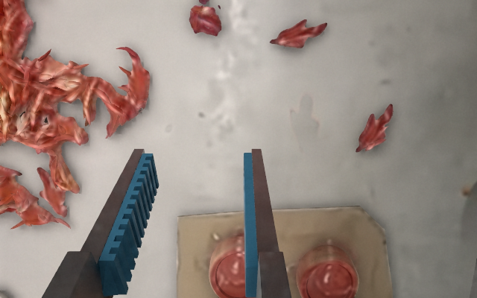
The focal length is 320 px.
Q1. Where does point [162, 46] sit laterally compared with the fingertips? Report lengths in cm. Tell me briefly.
A1. Around 3.6 centimetres left.

Q2. Does point [452, 185] lie left or right of the jaws? Tell me briefly.
A2. Right for point [452, 185].

Q3. From the jaws, how far left or right is point [467, 200]? Report lengths in cm. Tell me briefly.
A3. Just about 17.5 centimetres right.

Q4. Quick check: fingertips to point [162, 46], along the approach axis, how far? Report lengths in cm. Answer in a sentence.
A4. It's 11.7 centimetres.

